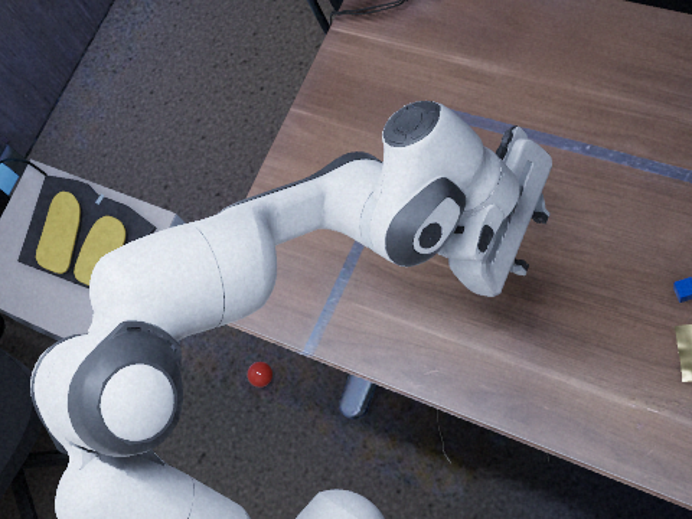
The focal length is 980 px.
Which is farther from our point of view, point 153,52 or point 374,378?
point 153,52

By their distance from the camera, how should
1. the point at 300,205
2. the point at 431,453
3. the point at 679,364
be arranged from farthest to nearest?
the point at 431,453 > the point at 679,364 > the point at 300,205

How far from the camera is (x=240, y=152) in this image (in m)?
2.729

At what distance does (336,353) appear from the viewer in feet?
4.967

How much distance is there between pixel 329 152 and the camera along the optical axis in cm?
164.6

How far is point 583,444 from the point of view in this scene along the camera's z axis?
1375 millimetres

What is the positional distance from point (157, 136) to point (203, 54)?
0.945 feet

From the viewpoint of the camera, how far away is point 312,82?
1.705 metres

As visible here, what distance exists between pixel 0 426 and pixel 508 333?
1.171 meters

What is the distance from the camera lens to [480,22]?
1663mm

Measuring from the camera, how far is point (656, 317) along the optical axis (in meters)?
1.413

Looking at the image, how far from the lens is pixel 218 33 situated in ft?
9.505

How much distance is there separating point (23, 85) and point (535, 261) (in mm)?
1867

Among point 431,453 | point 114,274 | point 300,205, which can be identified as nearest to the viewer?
point 114,274

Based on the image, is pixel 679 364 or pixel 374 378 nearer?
pixel 679 364

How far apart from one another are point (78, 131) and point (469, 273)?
78.85 inches

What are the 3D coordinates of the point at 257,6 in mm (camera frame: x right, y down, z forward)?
(-264, -752, 2897)

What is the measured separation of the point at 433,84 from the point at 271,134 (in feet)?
3.732

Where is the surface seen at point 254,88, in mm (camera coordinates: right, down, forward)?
(-263, -490, 2794)

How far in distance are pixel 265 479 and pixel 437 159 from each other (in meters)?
1.484

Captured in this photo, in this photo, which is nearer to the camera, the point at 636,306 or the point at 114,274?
the point at 114,274

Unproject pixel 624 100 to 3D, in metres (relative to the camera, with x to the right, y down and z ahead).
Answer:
(0.438, -0.250, 1.547)

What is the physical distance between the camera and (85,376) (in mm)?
843
